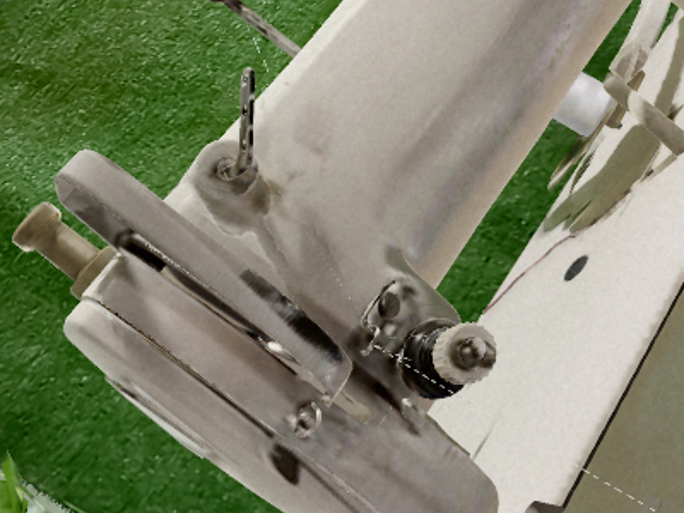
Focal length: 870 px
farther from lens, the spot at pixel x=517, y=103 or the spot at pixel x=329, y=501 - The spot at pixel x=517, y=103
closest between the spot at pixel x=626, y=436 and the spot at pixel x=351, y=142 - The spot at pixel x=351, y=142
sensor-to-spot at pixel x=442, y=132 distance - 27.8 centimeters
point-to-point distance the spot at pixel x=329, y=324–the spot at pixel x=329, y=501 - 5.0 centimeters
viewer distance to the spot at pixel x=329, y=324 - 25.8 centimeters
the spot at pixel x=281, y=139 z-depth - 26.9 centimeters
